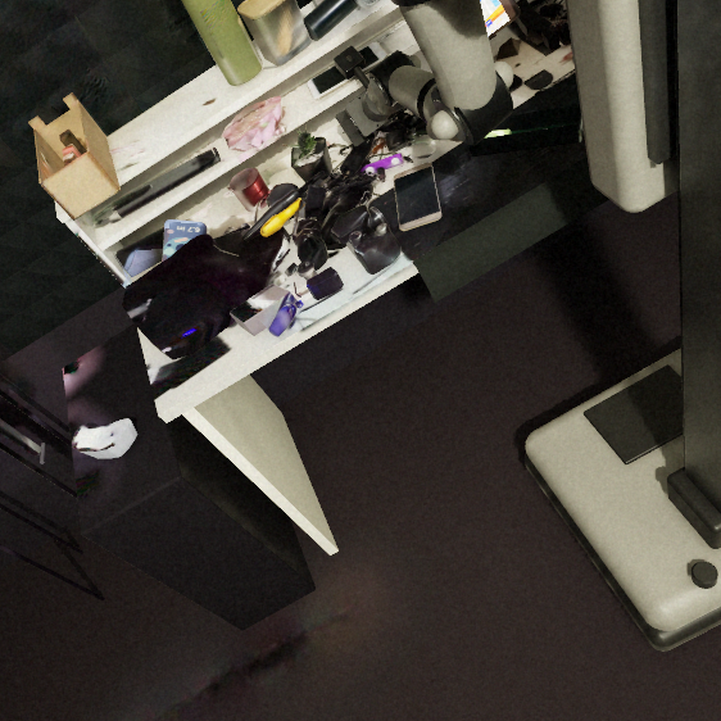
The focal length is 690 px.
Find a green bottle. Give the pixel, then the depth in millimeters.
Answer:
(221, 26), 1161 millimeters

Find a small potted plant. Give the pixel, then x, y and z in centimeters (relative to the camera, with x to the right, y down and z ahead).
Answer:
[303,163], at (-10.8, -36.5, 131.0)

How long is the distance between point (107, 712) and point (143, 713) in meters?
0.112

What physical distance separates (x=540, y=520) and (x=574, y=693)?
37.0 centimetres

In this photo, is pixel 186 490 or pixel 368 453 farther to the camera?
pixel 368 453

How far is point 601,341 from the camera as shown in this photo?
5.890 feet

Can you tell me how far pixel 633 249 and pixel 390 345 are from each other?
2.307ft

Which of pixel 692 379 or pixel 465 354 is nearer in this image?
pixel 692 379

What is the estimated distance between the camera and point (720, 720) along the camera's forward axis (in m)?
1.232

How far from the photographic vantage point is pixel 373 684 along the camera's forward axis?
1477 mm

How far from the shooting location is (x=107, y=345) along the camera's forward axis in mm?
1527

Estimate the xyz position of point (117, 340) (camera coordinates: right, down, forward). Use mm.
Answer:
(-544, -44, 1524)

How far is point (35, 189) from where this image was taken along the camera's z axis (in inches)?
54.76

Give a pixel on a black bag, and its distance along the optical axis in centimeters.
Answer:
[214,279], 120.1 centimeters

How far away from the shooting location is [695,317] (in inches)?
34.86

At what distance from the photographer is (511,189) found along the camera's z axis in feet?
3.740

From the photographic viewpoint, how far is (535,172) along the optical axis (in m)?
1.142

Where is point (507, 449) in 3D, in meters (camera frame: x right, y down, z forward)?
(0.358, 0.220, 1.706)

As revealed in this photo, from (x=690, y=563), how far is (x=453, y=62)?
94.9 centimetres

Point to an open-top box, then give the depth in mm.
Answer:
(82, 182), 1152 mm

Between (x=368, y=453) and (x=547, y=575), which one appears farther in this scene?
(x=368, y=453)
